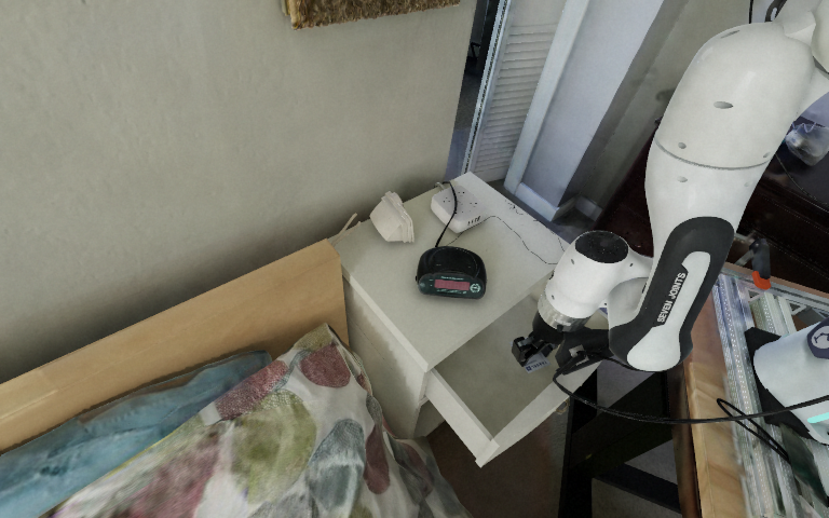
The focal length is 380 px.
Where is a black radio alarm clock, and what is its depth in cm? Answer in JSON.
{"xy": [449, 261], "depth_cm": 74.3}
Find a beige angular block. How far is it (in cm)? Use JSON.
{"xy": [394, 219], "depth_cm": 80.0}
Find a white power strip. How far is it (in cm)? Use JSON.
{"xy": [474, 208], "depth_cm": 87.1}
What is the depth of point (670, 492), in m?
1.051
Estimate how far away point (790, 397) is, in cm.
56.6
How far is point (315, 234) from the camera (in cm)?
86.7
